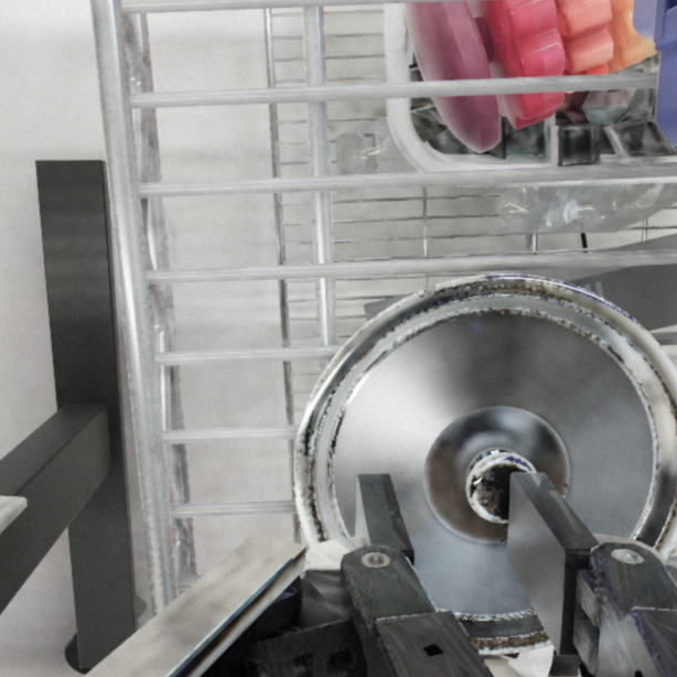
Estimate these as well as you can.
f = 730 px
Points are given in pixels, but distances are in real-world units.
distance from pixel column 491, row 22 to pixel column 586, row 344? Answer in a sentence. The distance is about 41.9 cm.
Estimate, in the real 3D scene, the distance from pixel column 545, row 665 to pixel column 501, row 434. Tell me briefly. About 49.7 cm, straight-line.
Check whether pixel column 545, row 665 lies at a greater depth than pixel column 184, row 391. (Y/N) N
What is the true 3D distance from pixel column 31, row 29 to pixel column 68, row 483? Tell me briefly. Looks like 51.0 cm.
From the camera, how far is pixel column 31, row 29? Answer in a sentence. That's 82.2 cm.
